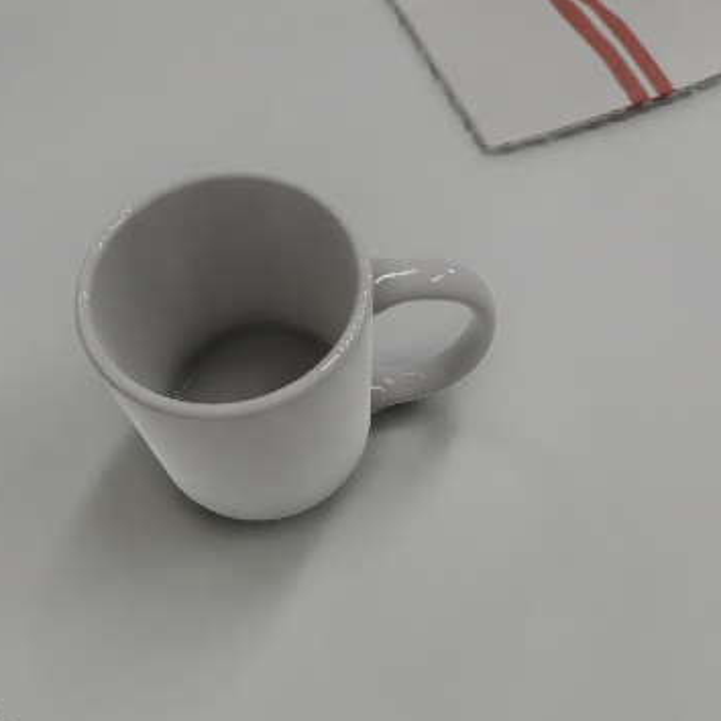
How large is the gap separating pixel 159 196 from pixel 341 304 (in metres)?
0.069

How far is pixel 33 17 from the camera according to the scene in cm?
39.7

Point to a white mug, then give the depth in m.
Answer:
(237,416), 0.186 m

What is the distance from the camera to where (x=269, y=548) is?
0.266 m

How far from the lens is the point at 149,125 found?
36.0 cm

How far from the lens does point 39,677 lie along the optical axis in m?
0.246

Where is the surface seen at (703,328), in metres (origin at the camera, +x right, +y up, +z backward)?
(0.139, 0.013, -0.307)

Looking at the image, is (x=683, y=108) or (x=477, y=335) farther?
(x=683, y=108)

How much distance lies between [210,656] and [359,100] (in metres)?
0.261

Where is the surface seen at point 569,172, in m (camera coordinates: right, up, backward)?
(0.096, 0.087, -0.346)

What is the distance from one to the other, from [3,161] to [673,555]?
1.096ft

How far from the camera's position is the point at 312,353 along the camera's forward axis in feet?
0.962

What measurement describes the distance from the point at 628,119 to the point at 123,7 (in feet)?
0.889

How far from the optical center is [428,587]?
0.851ft

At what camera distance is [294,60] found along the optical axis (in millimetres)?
381

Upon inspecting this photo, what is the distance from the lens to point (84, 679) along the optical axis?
0.246 m
